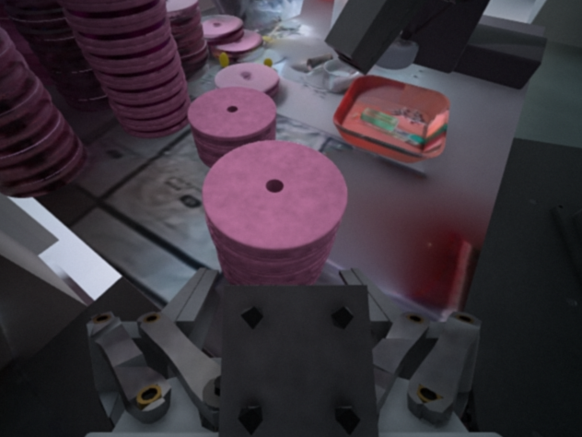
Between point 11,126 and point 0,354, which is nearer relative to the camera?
point 11,126

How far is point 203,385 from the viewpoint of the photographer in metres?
0.073

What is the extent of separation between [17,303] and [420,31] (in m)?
0.943

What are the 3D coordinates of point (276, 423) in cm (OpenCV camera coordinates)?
(-0.3, 3.5, 4.6)

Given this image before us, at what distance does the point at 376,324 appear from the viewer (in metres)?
0.118

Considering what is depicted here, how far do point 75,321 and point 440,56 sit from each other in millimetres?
1032

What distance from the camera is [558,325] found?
387 mm

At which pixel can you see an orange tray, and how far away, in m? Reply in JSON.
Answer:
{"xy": [410, 100], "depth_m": 0.358}

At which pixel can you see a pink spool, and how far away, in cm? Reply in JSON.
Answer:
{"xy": [51, 141], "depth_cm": 22.7}

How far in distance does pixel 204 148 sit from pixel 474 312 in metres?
0.408

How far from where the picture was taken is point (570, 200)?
0.523m

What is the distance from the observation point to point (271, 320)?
50 mm

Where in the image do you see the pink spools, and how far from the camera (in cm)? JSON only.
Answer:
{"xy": [151, 83], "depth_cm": 25.6}

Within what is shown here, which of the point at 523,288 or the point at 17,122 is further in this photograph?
the point at 523,288

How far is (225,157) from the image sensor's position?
0.176 meters

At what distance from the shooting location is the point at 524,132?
4.483 feet

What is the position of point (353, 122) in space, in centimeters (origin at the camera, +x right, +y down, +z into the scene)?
(7.4, -11.8, 33.6)

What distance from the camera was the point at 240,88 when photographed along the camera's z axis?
28.6 centimetres

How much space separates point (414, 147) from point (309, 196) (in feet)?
0.689

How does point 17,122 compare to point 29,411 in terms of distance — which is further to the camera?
point 29,411
